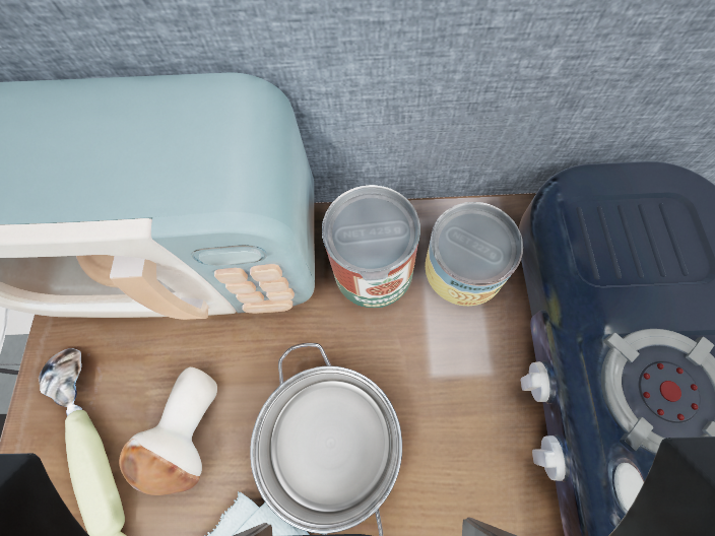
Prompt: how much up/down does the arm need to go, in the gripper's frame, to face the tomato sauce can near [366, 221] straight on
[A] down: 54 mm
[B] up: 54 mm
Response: B

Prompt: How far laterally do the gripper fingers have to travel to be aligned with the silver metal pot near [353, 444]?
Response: left: 10 mm

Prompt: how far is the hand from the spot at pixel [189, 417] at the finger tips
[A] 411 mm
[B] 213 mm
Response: B

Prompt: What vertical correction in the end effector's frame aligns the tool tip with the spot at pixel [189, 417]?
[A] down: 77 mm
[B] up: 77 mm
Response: A

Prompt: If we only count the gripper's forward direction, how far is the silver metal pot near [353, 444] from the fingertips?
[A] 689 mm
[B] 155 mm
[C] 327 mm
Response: B

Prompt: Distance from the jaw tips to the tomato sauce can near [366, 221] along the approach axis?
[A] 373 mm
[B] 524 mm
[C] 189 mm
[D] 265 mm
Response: C

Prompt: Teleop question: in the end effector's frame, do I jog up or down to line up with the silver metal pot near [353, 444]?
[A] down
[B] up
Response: A

